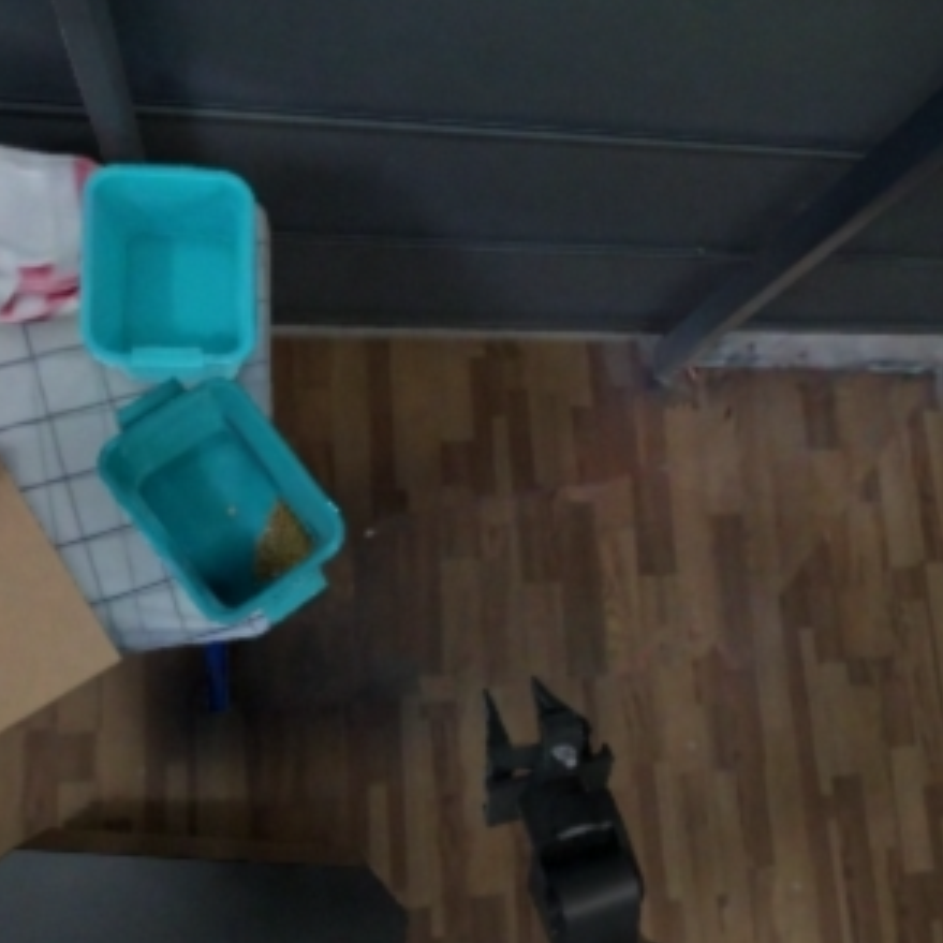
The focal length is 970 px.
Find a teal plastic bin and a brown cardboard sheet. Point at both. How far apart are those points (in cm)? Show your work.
Teal plastic bin: at (172, 294), depth ≈ 96.9 cm
Brown cardboard sheet: at (20, 648), depth ≈ 87.6 cm
Offset in the image plane ≈ 35.6 cm
Depth offset = 96.9 − 87.6 = 9.3 cm
Straight-line distance = √(offset in the image plane² + depth offset²) = √(35.6² + 9.3²) = 36.8 cm
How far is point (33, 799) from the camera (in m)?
1.537
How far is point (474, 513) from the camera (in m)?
1.789
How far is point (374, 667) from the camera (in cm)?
169.6
